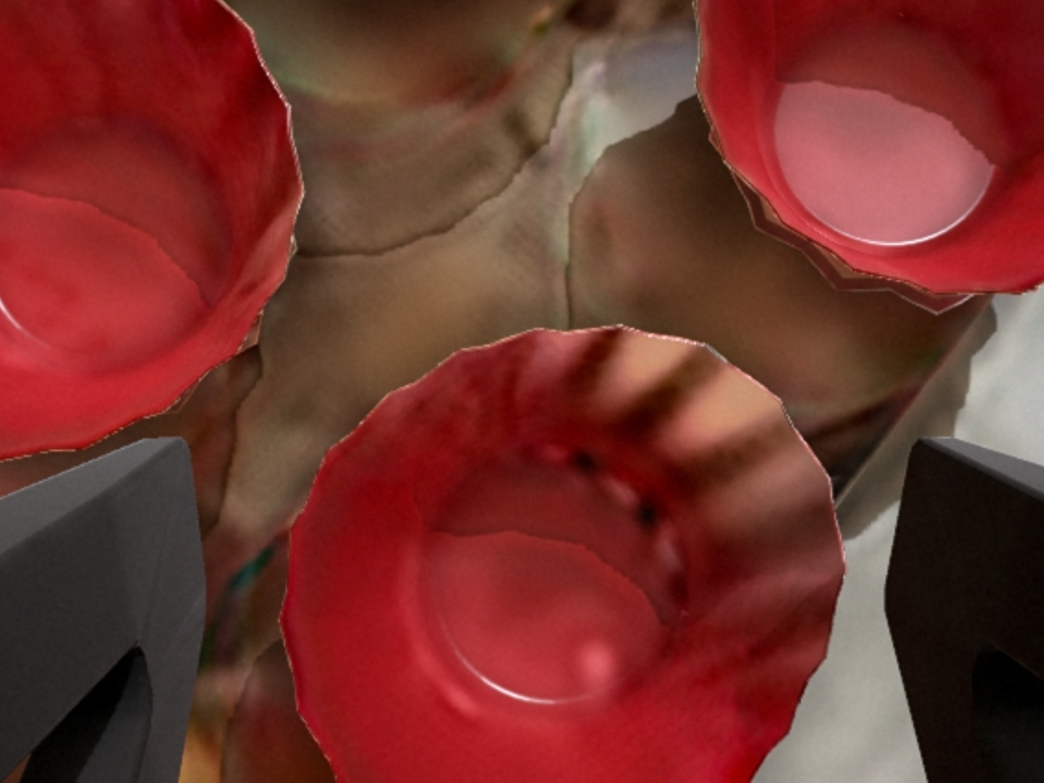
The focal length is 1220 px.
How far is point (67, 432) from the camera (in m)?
0.10
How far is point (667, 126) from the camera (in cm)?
12.1
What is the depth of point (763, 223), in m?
0.11
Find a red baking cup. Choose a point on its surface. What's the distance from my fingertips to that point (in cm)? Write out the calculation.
Where the fingertips would meet: at (547, 519), depth ≈ 8.5 cm
Red baking cup: at (684, 551), depth ≈ 11.2 cm
Ahead = object depth − fingertip depth = 11.2 − 8.5 = 2.7 cm
Right of the fingertips ≈ 1.4 cm
Down from the fingertips ≈ 0.7 cm
Total distance = √(ahead² + right² + down²) = √(2.7² + 1.4² + 0.7²) = 3.1 cm
